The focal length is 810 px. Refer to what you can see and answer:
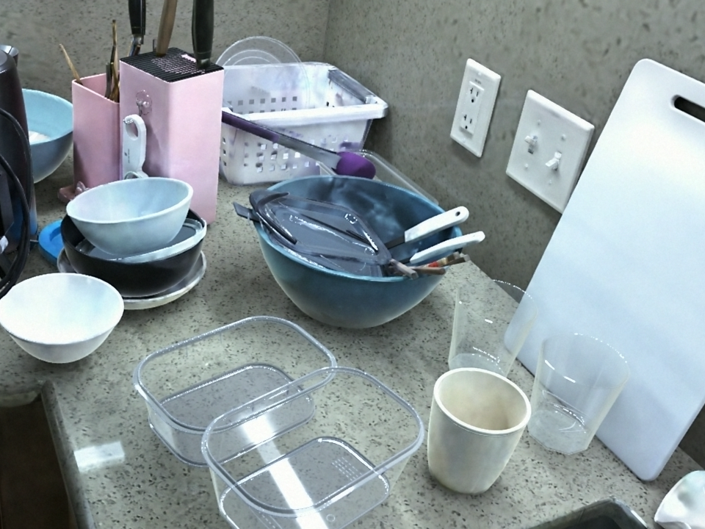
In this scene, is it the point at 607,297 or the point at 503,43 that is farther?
the point at 503,43

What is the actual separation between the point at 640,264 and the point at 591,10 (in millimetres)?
294

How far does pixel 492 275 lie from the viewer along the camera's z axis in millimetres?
1141

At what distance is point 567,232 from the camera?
3.057ft

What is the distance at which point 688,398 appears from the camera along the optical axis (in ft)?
2.63

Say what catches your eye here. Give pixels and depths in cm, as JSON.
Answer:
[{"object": "clear glass", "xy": [502, 317], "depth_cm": 95.3}, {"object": "clear plastic container", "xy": [298, 469], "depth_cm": 77.6}, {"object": "wooden handled knife", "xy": [167, 12], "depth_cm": 100.4}, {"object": "blue bowl", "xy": [305, 289], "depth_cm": 92.2}, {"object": "white bowl", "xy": [81, 325], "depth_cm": 89.0}]

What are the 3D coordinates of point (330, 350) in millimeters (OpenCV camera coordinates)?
(-25, 100, 948)

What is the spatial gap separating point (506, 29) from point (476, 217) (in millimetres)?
258

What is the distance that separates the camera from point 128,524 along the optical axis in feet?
2.28

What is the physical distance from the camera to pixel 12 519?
953 mm

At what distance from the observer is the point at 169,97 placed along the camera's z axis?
976mm

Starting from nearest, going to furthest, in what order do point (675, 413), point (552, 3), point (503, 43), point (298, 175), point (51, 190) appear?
point (675, 413)
point (552, 3)
point (503, 43)
point (51, 190)
point (298, 175)

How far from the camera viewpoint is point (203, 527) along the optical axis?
27.75 inches

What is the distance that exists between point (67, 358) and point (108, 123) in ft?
1.23

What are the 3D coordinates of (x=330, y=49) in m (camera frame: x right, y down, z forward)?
(-0.039, -0.384, 1.457)

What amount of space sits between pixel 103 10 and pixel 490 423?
2.902ft

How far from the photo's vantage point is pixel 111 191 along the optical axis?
3.353 feet
